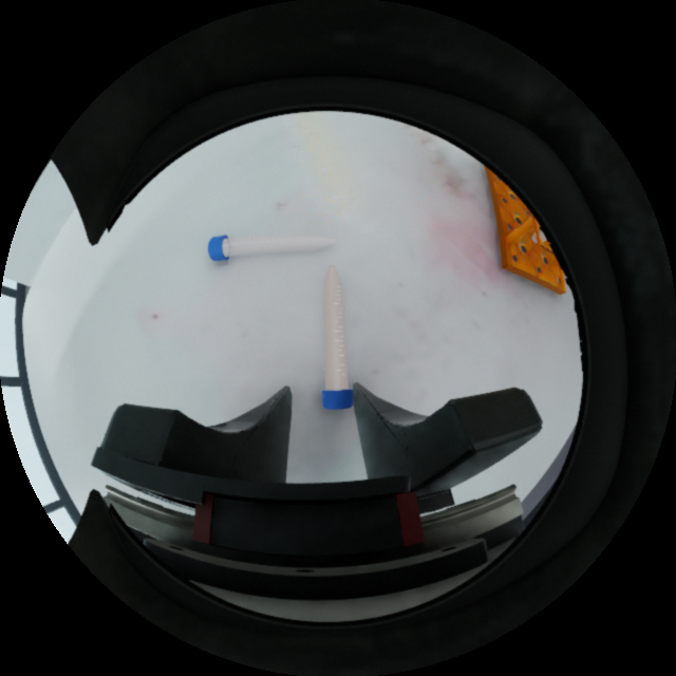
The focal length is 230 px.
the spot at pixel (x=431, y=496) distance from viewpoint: 6.3 cm
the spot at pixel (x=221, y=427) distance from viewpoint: 6.9 cm
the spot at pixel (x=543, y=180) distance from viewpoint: 1.0 cm
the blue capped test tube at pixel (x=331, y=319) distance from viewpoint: 15.7 cm
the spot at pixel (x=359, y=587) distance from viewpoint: 1.6 cm
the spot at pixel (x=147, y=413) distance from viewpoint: 3.3 cm
